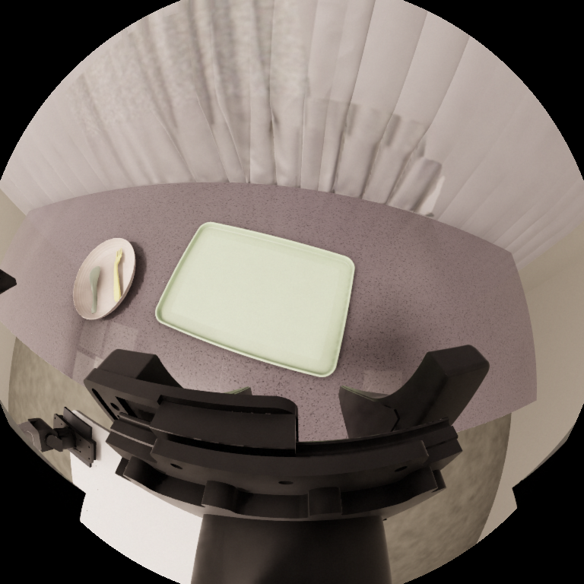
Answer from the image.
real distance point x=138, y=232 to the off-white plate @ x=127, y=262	3.9 in
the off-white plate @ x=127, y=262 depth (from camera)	16.6 in
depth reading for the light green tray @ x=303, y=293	16.8 in
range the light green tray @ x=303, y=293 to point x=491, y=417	24.5 in
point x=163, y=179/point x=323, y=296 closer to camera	point x=323, y=296
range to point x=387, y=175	19.0 in
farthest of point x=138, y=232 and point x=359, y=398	point x=138, y=232
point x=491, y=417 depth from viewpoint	12.9 in
